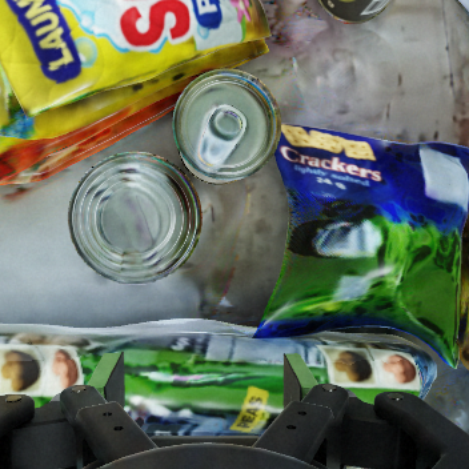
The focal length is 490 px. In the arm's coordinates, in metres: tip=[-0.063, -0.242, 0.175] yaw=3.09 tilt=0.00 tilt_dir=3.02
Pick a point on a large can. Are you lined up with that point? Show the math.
Large can: at (140, 231)
Spot straight below the gripper: (201, 304)
Gap right in the picture ≈ -0.034 m
Gap up in the picture ≈ 0.056 m
Picture right, in the arm's axes = (cos(yaw), sin(yaw)) = (cos(3.09), sin(3.09)) = (-0.999, 0.052)
Picture up, in the arm's axes = (-sin(yaw), cos(yaw)) = (-0.052, -0.999)
Move = gap right × picture right + gap up × picture up = -0.034 × (-0.999, 0.052) + 0.056 × (-0.052, -0.999) = (0.031, -0.058) m
Target = tip + move = (-0.063, -0.242) + (0.031, -0.058) = (-0.032, -0.300) m
Length of the move = √(0.031² + (-0.058)²) = 0.066 m
Lined up (within 0.02 m)? 0.066 ≥ 0.02, so no
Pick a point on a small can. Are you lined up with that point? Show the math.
Small can: at (224, 125)
Spot straight below the gripper: (201, 304)
Gap right in the picture ≈ 0.010 m
Gap up in the picture ≈ 0.111 m
Picture right, in the arm's axes = (cos(yaw), sin(yaw)) = (cos(3.09), sin(3.09)) = (-0.999, 0.052)
Picture up, in the arm's axes = (-sin(yaw), cos(yaw)) = (-0.052, -0.999)
Move = gap right × picture right + gap up × picture up = 0.010 × (-0.999, 0.052) + 0.111 × (-0.052, -0.999) = (-0.016, -0.110) m
Target = tip + move = (-0.063, -0.242) + (-0.016, -0.110) = (-0.079, -0.352) m
Length of the move = √((-0.016)² + (-0.110)²) = 0.111 m
Lined up (within 0.02 m)? 0.111 ≥ 0.02, so no
